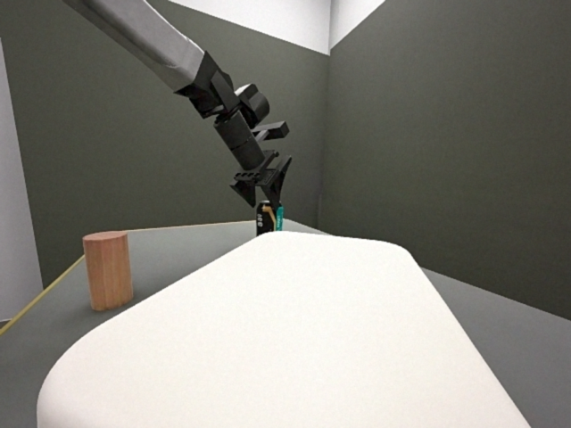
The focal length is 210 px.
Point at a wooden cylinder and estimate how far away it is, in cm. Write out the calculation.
Pixel: (111, 254)
Endpoints: (104, 232), (113, 308)
Span in the image = sqrt((113 - 104)**2 + (308 - 232)**2) = 77 px
Physical span ~ 9.9 cm
Distance = focal length * physical span / span in the image = 210 * 9.9 / 77 = 27.0 cm
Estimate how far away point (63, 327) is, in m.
0.23
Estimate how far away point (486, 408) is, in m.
0.07
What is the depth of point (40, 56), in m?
1.08
